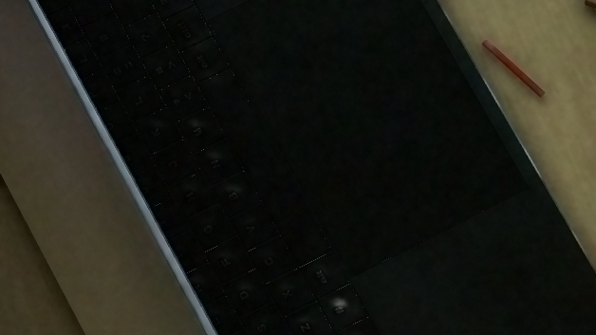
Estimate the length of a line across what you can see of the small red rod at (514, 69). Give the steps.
True size ≈ 4.2 cm
Endpoints: (483, 40), (543, 95)
Size in the image = √((543 - 483)² + (95 - 40)²) = 81 px
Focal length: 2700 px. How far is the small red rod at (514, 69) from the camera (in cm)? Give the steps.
Distance from the camera = focal length · true size / size in the image = 2700 · 4.2 / 81 = 140.0 cm
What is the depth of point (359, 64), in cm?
134.6
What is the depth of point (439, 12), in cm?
135.7
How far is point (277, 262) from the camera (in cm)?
131.3
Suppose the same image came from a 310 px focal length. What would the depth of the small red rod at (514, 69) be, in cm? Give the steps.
Distance from the camera = focal length · true size / size in the image = 310 · 4.2 / 81 = 16.1 cm
